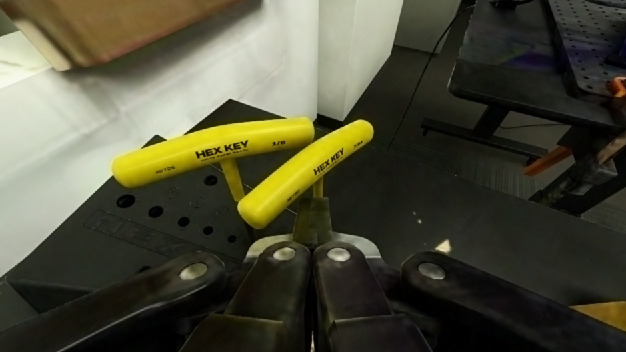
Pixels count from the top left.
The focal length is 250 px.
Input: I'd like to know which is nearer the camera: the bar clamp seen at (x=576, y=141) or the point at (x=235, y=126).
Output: point at (x=235, y=126)
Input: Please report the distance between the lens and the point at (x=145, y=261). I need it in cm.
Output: 15.6
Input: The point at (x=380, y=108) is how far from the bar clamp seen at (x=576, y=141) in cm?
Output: 127.1
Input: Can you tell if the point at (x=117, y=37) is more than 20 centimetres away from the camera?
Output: yes
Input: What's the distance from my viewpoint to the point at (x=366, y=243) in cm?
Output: 7.0
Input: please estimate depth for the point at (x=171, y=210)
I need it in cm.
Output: 17.8
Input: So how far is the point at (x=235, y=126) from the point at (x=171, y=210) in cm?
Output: 11.5
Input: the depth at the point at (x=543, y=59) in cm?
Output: 37.8
